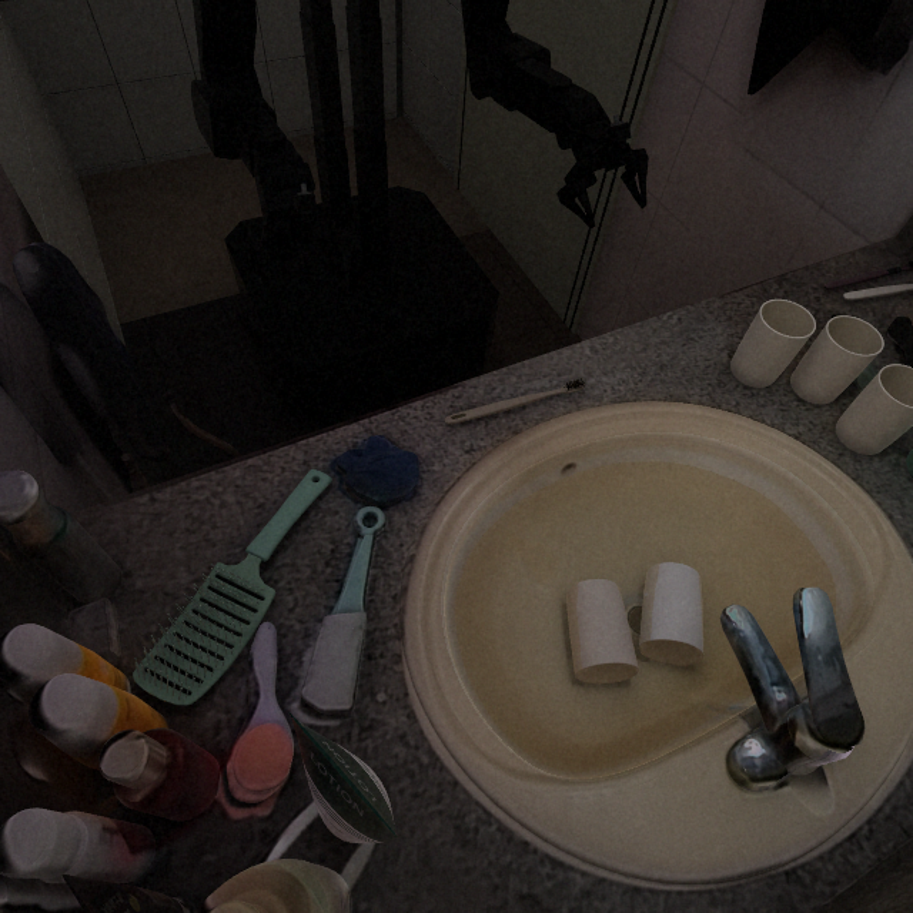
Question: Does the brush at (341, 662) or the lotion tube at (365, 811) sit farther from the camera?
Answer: The brush is the more distant one.

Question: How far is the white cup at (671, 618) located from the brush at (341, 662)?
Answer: Looks like 336mm.

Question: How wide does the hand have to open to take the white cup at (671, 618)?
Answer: It's about 50mm across.

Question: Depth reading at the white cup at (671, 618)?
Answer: Looks like 647mm.

